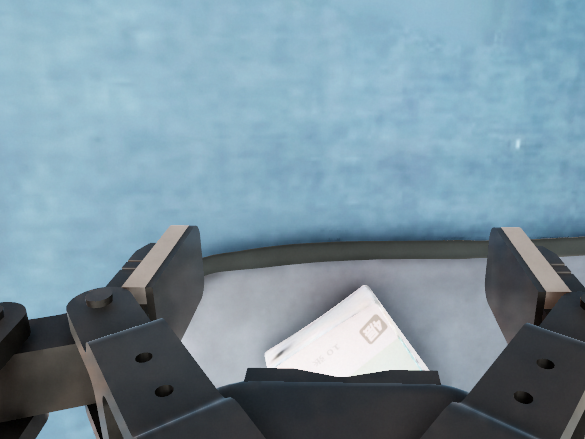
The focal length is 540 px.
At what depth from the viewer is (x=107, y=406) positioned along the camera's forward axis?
0.09 meters

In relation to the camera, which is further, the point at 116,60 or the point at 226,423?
the point at 116,60

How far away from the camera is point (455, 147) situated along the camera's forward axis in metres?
0.23

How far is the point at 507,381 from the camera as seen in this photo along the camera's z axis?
0.07 meters

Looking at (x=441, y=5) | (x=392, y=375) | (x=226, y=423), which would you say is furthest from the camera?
(x=441, y=5)

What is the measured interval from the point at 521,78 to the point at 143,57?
154 mm

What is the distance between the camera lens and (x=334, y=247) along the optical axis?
0.23m

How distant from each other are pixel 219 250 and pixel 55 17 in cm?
11.1

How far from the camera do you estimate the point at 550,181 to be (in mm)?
231

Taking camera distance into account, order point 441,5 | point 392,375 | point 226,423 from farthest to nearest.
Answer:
point 441,5 → point 392,375 → point 226,423

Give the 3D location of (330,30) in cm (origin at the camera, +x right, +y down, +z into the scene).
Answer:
(1.5, -7.5, 21.3)

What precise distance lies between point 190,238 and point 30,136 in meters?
0.12

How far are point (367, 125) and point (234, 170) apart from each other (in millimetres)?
58

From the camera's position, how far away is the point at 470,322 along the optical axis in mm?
240

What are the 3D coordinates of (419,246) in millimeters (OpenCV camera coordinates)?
(54, 11, 229)

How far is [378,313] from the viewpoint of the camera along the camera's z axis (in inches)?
8.57

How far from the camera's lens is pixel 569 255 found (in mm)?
232

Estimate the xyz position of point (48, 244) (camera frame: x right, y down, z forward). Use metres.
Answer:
(-0.101, 0.010, 0.233)

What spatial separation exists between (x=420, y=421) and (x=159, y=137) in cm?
17.4

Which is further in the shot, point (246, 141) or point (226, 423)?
point (246, 141)

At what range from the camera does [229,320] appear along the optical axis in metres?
0.24

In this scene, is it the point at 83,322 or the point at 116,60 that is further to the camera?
the point at 116,60

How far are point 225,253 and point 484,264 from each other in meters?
0.11
